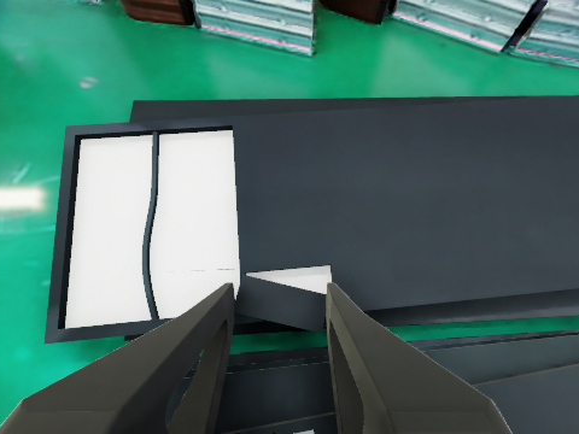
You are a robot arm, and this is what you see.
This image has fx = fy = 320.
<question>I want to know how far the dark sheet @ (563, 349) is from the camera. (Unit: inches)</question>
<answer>about 4.7in</answer>
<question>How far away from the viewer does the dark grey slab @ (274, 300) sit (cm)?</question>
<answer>about 12.8cm</answer>
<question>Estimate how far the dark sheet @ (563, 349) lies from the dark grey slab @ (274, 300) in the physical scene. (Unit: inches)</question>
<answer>about 4.5in</answer>
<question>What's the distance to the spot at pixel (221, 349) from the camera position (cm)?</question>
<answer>about 11.1cm</answer>
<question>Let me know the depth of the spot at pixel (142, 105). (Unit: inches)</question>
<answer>about 6.7in</answer>
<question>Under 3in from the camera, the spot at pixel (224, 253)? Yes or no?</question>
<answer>no</answer>
